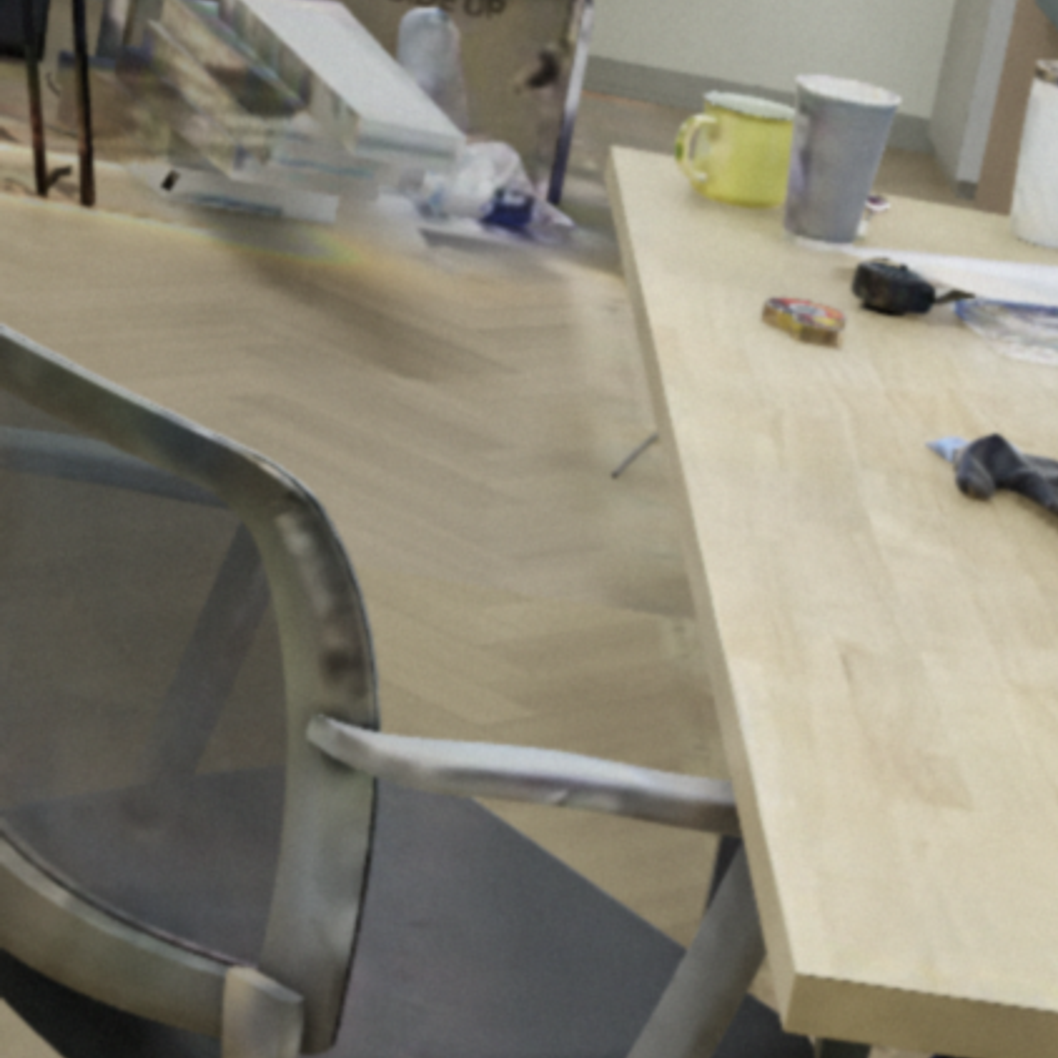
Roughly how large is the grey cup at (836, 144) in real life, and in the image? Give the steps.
Real size ≈ 15.5 cm
Edges: (815, 250), (849, 80)
Apparent size = √((849 − 815)² + (250 − 80)²) = 173 px
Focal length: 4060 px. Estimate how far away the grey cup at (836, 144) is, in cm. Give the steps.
Distance from the camera = focal length × real size ÷ apparent size = 4060 × 15.5 ÷ 173 = 363.8 cm
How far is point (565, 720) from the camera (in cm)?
423.5
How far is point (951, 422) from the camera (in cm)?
295.5
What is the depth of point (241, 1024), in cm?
212.8
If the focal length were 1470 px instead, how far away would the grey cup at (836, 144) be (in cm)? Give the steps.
Distance from the camera = focal length × real size ÷ apparent size = 1470 × 15.5 ÷ 173 = 131.7 cm
